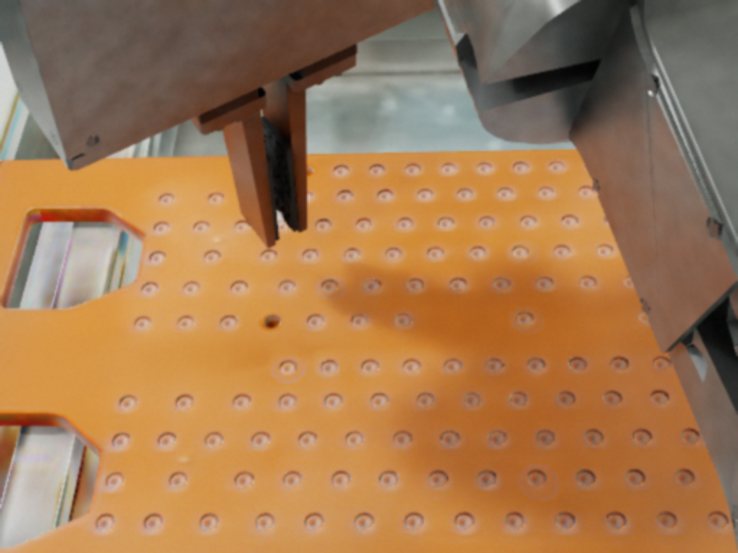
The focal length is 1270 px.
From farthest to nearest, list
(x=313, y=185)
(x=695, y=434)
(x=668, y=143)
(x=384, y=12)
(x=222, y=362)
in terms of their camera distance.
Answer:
(x=313, y=185) > (x=222, y=362) > (x=695, y=434) > (x=384, y=12) > (x=668, y=143)

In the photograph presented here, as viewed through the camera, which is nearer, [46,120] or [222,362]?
[46,120]

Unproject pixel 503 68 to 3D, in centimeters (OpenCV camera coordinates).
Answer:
(2.3, -3.5, 21.4)

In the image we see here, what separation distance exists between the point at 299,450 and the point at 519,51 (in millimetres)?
316

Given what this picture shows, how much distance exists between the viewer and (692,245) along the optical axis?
20.4cm

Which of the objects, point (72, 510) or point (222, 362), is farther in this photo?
point (72, 510)

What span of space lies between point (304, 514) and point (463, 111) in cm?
45.4

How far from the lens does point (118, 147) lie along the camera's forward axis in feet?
1.396

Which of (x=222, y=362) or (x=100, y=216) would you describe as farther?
(x=100, y=216)

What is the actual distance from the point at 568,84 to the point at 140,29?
7.90 inches

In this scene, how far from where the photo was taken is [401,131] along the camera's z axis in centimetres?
86.7

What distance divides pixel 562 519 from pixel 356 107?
1.534 ft

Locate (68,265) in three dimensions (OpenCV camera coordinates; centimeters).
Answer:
(-14.0, -0.5, 59.1)

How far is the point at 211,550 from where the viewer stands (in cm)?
47.3

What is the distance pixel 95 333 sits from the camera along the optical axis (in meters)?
0.548

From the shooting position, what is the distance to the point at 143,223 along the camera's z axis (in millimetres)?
591

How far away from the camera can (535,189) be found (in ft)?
1.945

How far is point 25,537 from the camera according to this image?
0.494 m

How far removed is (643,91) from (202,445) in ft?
1.097

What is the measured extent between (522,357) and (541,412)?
0.029 metres

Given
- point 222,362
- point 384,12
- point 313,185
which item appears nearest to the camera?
point 384,12

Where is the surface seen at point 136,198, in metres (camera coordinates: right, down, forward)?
(-0.111, -0.037, 0.603)

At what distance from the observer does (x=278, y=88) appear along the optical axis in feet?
1.561
